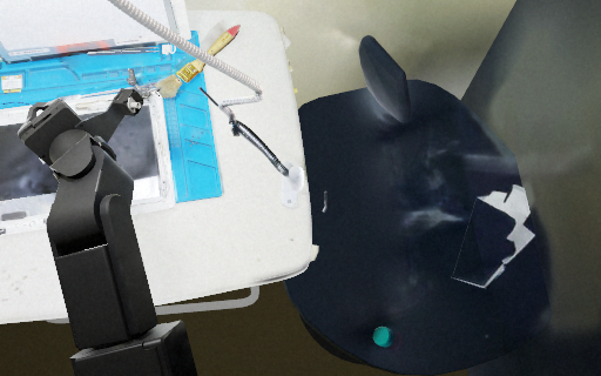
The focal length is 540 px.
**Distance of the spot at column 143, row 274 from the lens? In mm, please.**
588

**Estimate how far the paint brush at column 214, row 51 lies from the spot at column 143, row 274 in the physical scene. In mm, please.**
415

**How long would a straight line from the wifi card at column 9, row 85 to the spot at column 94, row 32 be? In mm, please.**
155

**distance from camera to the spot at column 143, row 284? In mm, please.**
583

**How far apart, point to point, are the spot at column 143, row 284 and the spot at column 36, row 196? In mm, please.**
304

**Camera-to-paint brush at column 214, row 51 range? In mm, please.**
860

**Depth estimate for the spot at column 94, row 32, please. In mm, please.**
829

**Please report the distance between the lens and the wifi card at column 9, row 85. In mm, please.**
832

